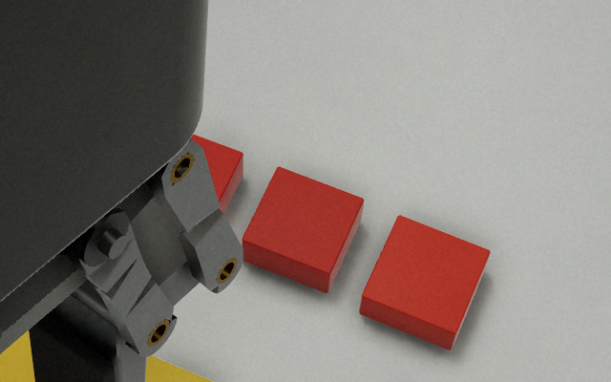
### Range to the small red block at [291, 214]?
18.2 inches.

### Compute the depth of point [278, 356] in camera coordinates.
17.9 inches.

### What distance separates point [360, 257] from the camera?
18.6 inches.

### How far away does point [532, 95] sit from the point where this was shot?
19.8 inches.

